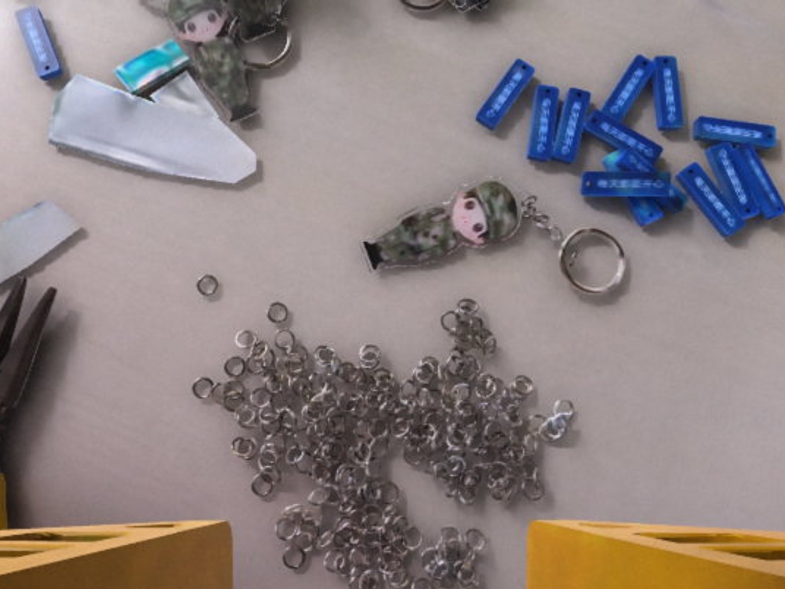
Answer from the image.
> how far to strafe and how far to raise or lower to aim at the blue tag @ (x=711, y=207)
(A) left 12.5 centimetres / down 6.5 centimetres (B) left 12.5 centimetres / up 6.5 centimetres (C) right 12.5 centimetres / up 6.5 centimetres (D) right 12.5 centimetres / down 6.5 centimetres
(C)
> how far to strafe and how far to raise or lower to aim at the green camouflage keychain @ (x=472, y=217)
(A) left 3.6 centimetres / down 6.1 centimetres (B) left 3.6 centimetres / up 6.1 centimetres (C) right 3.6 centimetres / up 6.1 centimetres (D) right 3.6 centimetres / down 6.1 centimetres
(C)
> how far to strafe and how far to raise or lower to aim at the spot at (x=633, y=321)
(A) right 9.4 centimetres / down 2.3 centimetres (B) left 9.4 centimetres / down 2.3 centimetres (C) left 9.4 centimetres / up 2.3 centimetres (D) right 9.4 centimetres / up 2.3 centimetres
(D)
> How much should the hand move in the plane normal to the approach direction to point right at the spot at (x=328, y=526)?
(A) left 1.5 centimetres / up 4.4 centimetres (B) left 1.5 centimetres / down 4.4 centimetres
(B)
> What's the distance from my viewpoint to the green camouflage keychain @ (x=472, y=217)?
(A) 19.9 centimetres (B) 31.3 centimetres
(A)
